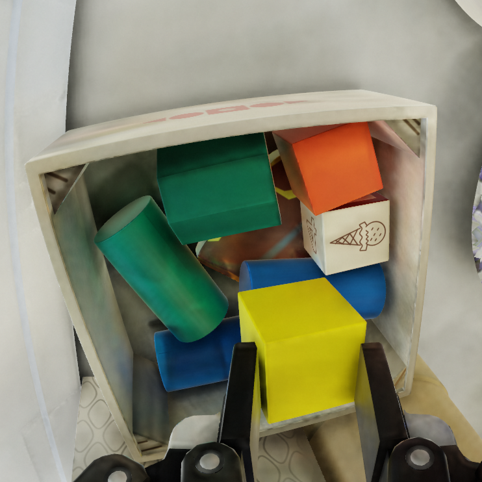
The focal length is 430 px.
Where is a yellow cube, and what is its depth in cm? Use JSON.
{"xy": [295, 337], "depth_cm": 11.0}
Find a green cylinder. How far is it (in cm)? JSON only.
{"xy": [182, 297], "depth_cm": 17.0}
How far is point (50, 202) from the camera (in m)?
0.11
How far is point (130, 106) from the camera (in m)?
0.16
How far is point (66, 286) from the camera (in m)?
0.12
